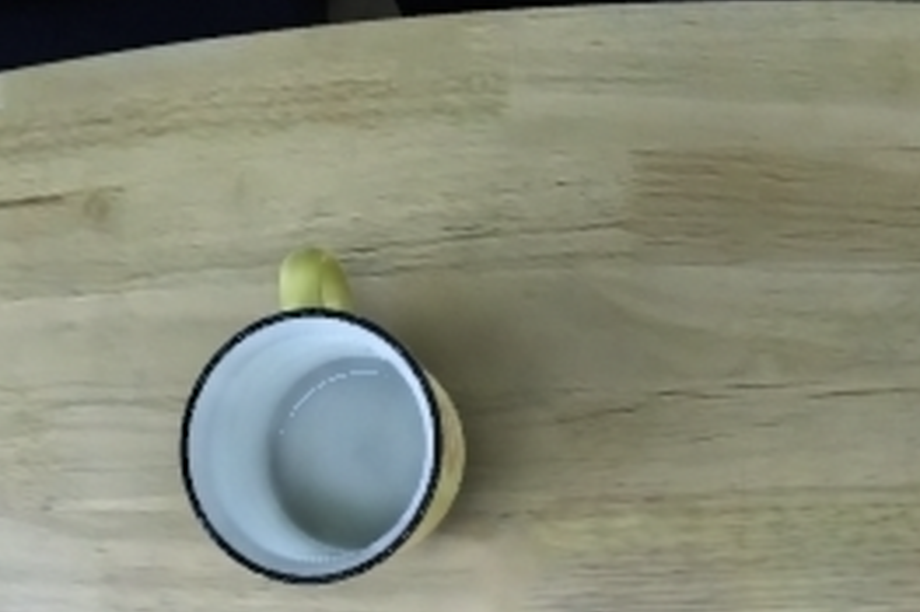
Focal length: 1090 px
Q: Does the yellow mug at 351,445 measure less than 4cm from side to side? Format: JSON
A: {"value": false}
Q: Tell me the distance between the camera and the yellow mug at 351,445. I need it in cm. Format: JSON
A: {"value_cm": 45.0}
